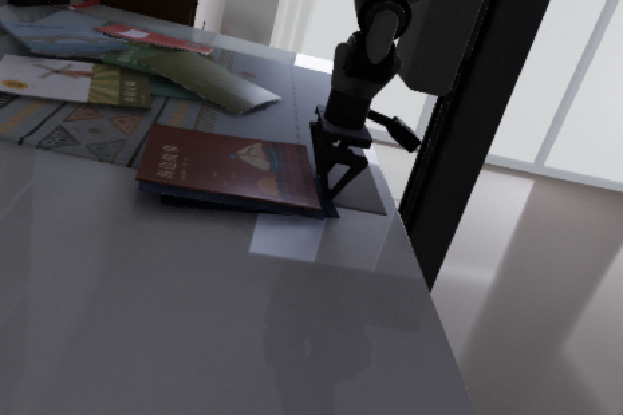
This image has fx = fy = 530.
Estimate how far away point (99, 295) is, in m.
0.463
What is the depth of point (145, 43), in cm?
113.4
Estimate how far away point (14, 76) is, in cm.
81.4
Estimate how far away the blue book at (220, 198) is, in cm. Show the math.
True size ≈ 22.4 cm
Opposite edges: (139, 185), (324, 215)
Size in the image = sqrt((324 - 139)^2 + (215 - 185)^2) = 187 px
Distance = focal length * true size / size in the image = 530 * 22.4 / 187 = 63.5 cm
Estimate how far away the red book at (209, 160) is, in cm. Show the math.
True size ≈ 22.4 cm
Opposite edges: (144, 150), (313, 178)
Size in the image = sqrt((313 - 144)^2 + (178 - 150)^2) = 171 px
Distance = focal length * true size / size in the image = 530 * 22.4 / 171 = 69.4 cm
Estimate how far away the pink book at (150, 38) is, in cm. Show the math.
True size ≈ 23.3 cm
Opposite edges: (103, 26), (208, 53)
Size in the image = sqrt((208 - 103)^2 + (53 - 26)^2) = 108 px
Distance = focal length * true size / size in the image = 530 * 23.3 / 108 = 114.3 cm
